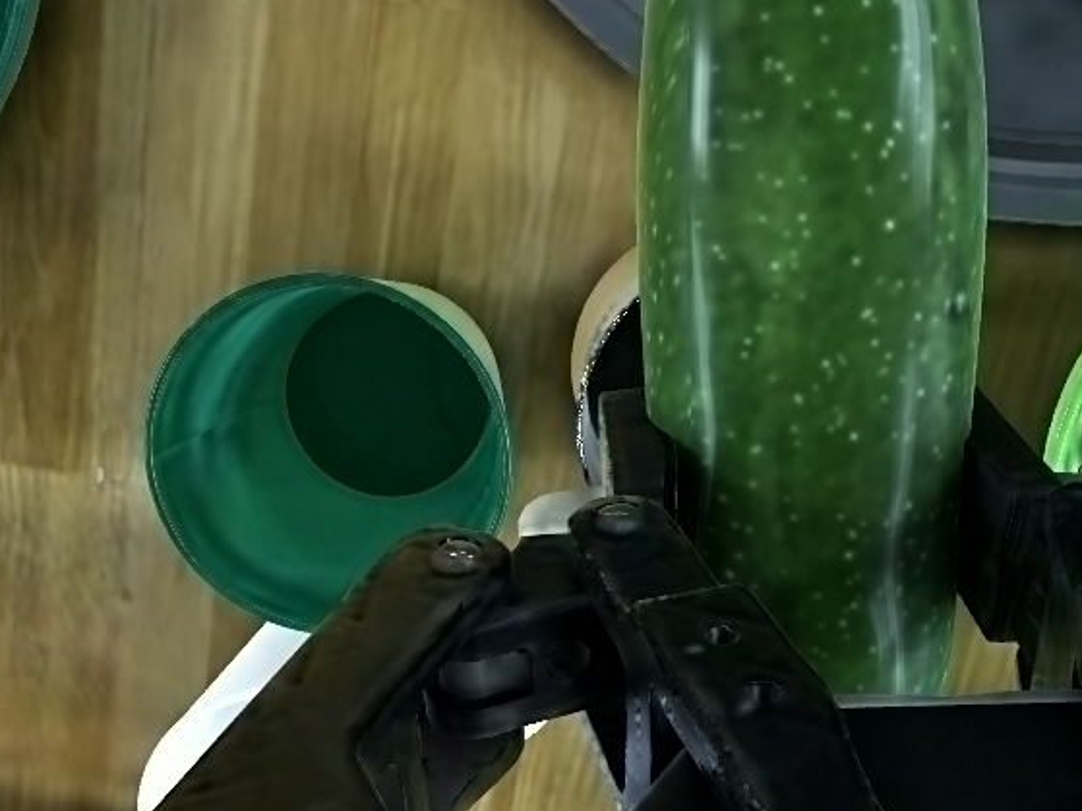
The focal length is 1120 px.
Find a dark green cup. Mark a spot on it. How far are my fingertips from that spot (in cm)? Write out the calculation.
Where the fingertips would meet: pixel (780, 440), depth ≈ 17.1 cm
Dark green cup: pixel (302, 434), depth ≈ 29.9 cm
Forward = object depth − fingertip depth = 29.9 − 17.1 = 12.8 cm
Right of the fingertips ≈ -9.7 cm
Down from the fingertips ≈ -0.7 cm
Distance = √(forward² + right² + down²) = √(12.8² + (-9.7)² + (-0.7)²) = 16.1 cm
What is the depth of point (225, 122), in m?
0.291
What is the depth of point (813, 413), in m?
0.134
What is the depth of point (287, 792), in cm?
9.0
